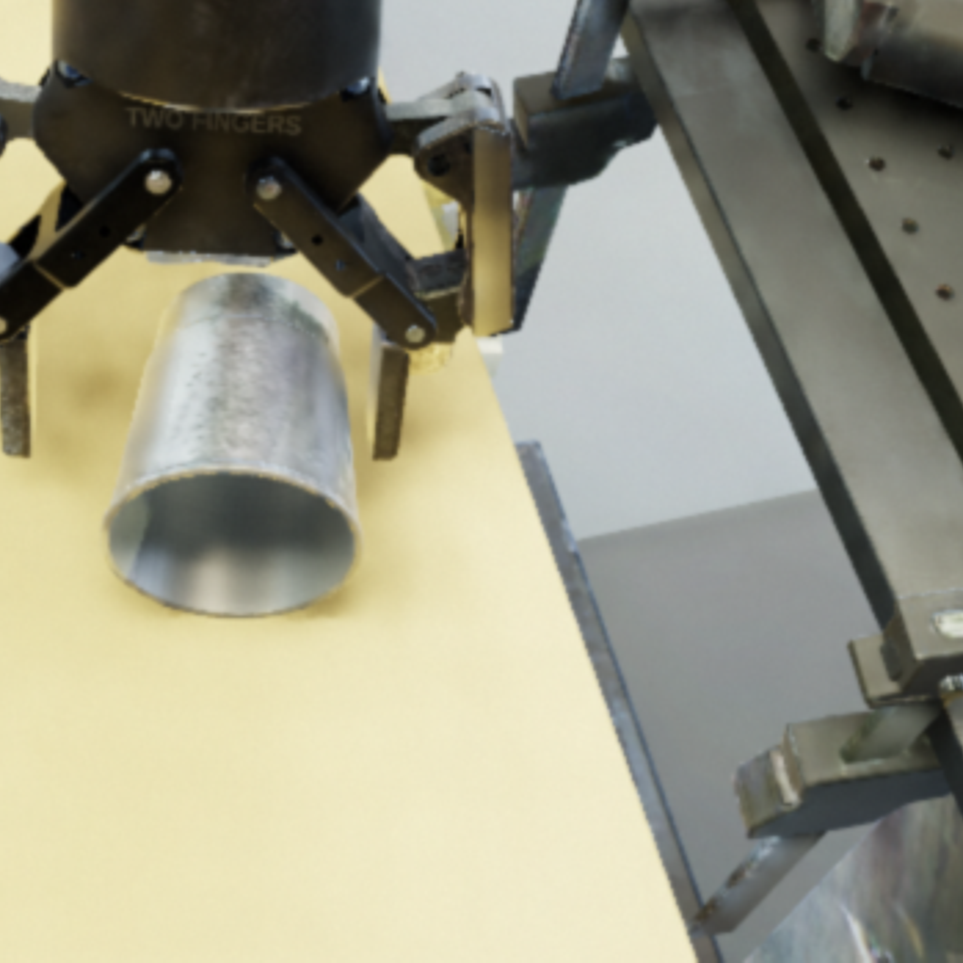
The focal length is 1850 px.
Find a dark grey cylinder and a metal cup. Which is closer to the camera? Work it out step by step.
Dark grey cylinder: at (887, 26), depth ~ 57.8 cm
Metal cup: at (191, 467), depth ~ 43.1 cm
Depths: 43.1 < 57.8
Closer: metal cup
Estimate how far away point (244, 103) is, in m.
0.398
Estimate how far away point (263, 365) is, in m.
0.457
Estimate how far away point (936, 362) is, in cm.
55.1
